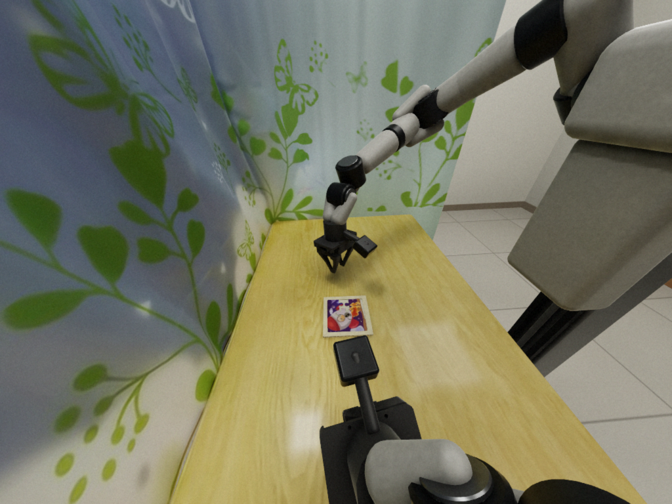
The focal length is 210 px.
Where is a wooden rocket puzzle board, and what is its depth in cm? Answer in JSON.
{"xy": [369, 323], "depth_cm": 46.7}
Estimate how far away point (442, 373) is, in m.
0.384
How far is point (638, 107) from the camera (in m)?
0.266
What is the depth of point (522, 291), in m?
1.505
